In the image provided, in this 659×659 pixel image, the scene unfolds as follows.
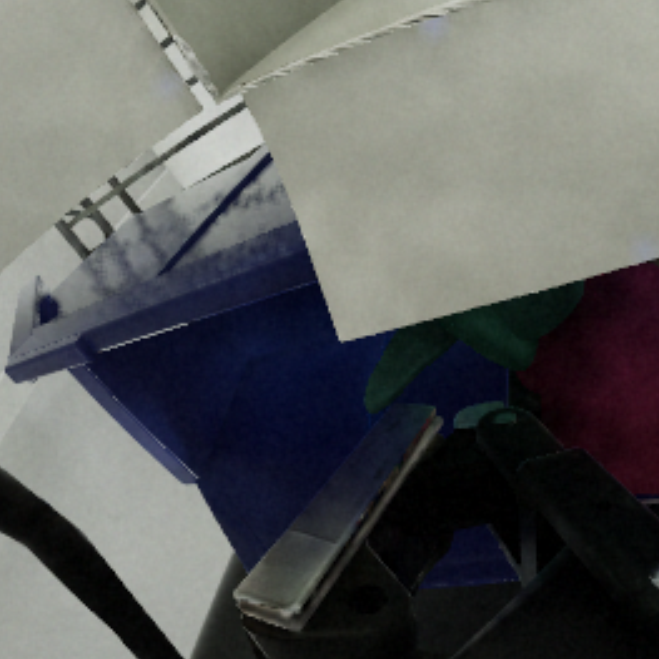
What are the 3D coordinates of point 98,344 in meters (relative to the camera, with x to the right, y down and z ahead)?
(-0.056, 0.005, 0.143)

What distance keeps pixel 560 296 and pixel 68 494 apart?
0.886 m

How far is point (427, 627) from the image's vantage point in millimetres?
272

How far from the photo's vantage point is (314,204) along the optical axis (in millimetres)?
87

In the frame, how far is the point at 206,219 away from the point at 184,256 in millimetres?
21

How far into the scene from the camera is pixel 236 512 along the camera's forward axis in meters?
0.260

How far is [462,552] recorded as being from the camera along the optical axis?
18.7 cm

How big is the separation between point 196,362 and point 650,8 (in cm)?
27.7

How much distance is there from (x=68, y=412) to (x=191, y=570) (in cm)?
31.5

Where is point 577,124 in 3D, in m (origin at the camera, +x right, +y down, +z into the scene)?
(0.030, -0.025, 0.068)

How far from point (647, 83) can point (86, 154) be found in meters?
0.077

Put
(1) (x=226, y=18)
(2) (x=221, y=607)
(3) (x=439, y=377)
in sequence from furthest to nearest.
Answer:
(2) (x=221, y=607)
(3) (x=439, y=377)
(1) (x=226, y=18)

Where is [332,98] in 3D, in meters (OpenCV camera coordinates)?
(0.000, -0.031, 0.080)

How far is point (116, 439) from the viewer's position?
942mm

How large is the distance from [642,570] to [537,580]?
0.062 feet

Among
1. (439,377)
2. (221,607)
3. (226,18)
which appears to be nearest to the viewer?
(226,18)

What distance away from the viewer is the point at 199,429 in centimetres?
29.9

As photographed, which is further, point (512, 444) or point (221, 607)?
point (221, 607)

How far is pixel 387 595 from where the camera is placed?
78 millimetres

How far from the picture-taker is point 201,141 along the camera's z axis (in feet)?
3.728

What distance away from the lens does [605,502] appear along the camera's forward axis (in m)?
0.080

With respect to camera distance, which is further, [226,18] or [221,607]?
[221,607]
